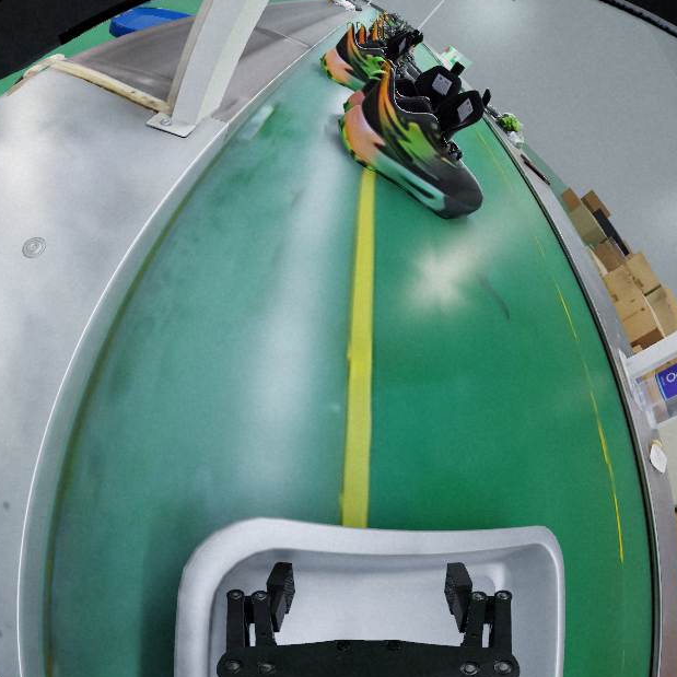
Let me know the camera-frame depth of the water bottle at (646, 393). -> 534mm.
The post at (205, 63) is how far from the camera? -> 196mm.
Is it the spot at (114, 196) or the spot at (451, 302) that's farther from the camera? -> The spot at (451, 302).
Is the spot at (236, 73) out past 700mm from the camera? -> No.
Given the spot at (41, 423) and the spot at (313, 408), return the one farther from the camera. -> The spot at (313, 408).
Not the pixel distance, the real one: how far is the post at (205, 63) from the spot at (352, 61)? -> 457mm.
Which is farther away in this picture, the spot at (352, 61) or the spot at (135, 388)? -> The spot at (352, 61).
